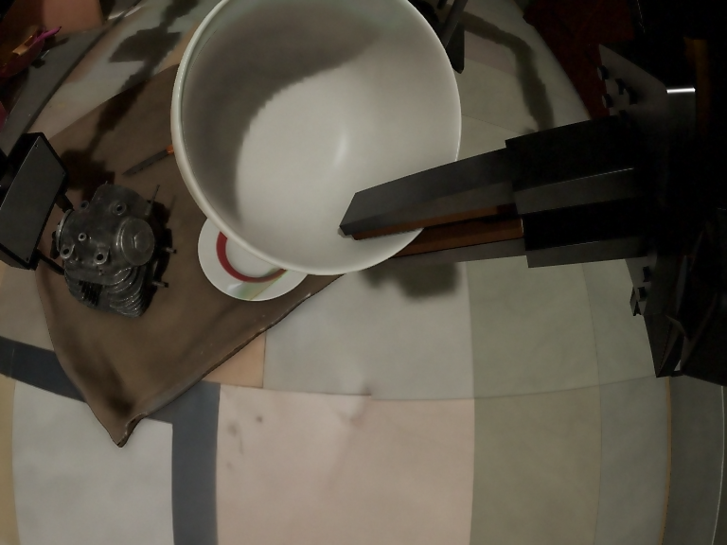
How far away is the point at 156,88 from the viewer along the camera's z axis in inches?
21.58

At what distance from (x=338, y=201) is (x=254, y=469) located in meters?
0.398

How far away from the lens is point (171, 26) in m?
0.653

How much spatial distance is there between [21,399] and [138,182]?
0.419 metres

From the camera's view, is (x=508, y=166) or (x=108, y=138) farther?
(x=108, y=138)

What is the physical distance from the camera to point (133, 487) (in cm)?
31.1

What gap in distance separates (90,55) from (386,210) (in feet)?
3.534

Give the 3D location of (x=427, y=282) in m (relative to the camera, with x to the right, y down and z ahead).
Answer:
(0.100, 0.016, 0.518)

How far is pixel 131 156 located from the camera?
0.479 m

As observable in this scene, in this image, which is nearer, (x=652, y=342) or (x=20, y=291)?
(x=652, y=342)

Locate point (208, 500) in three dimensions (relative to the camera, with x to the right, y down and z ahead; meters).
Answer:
(-0.203, 0.298, 0.334)

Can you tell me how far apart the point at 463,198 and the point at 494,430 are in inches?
19.39

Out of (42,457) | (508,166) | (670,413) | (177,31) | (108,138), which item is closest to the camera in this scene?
(508,166)

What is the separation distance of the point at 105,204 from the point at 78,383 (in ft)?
0.813

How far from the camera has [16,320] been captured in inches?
13.17

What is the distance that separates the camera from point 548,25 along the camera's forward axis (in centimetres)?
105.6

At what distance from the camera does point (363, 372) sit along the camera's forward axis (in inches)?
17.56

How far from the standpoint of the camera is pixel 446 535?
37.5cm

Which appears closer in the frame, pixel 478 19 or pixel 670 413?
pixel 670 413

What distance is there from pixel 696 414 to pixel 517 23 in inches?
64.75

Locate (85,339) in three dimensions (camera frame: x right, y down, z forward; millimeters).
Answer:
(-403, 97, 361)

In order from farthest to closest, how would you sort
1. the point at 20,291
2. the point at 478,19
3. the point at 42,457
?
the point at 478,19 → the point at 20,291 → the point at 42,457

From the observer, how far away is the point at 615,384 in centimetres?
53.1
